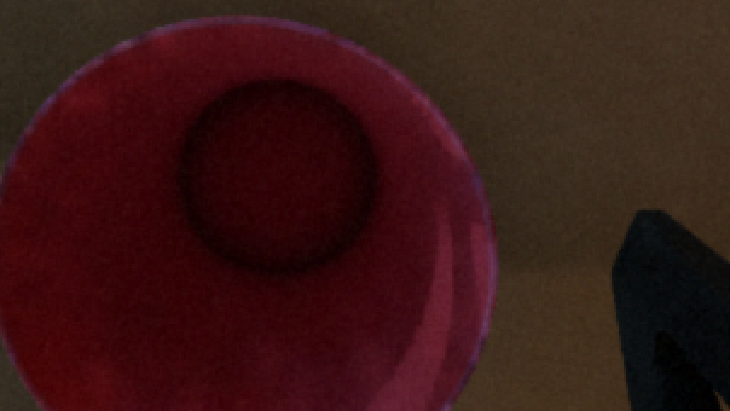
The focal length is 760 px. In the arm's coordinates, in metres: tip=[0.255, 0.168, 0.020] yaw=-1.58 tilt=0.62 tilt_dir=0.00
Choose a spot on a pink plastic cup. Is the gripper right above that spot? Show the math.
Pink plastic cup: at (180, 252)
Spot straight below the gripper: (287, 144)
Gap right in the image ≈ -0.026 m
Gap up in the image ≈ -0.024 m
Image right, in the arm's axes = (cos(yaw), sin(yaw)) = (cos(-1.58), sin(-1.58)) = (-0.009, -1.000)
Image up, in the arm's axes = (-sin(yaw), cos(yaw)) = (1.000, -0.009)
Move = gap right × image right + gap up × image up = -0.026 × (-0.009, -1.000) + (-0.024) × (1.000, -0.009) = (-0.024, 0.026) m
New position = tip + move = (0.255, 0.168) + (-0.024, 0.026) = (0.231, 0.194) m
Length of the move = √((-0.024)² + 0.026²) = 0.035 m
Lined up (within 0.02 m)? 0.035 ≥ 0.02, so no
